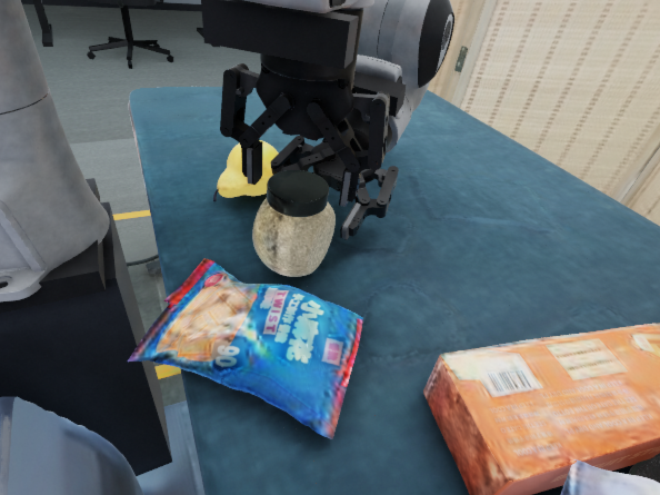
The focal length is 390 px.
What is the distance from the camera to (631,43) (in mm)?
767

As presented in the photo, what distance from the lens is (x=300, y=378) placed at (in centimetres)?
29.2

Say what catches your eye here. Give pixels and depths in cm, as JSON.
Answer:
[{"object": "blue snack bag", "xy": [253, 356], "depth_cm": 29.3}, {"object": "orange box", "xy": [531, 411], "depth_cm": 26.9}, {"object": "speckled jar", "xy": [299, 244], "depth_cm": 36.9}]

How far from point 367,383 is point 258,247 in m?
0.165

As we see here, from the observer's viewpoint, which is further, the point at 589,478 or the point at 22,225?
the point at 22,225

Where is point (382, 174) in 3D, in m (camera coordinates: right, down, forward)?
(0.060, -0.084, 0.440)

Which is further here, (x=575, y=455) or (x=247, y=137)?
(x=247, y=137)

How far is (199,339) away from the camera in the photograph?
30.3 cm

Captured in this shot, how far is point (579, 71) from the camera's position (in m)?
0.840

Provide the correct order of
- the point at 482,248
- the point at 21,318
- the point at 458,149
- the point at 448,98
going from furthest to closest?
1. the point at 448,98
2. the point at 458,149
3. the point at 482,248
4. the point at 21,318

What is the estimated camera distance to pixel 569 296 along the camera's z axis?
0.445m

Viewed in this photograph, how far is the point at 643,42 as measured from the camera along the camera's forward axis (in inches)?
29.71

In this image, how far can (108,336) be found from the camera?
1.407 feet

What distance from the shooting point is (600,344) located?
324mm

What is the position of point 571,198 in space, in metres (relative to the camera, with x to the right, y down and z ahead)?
(0.394, -0.080, 0.631)

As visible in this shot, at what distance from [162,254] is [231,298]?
0.133 metres

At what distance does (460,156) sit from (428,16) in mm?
324

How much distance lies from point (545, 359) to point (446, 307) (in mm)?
116
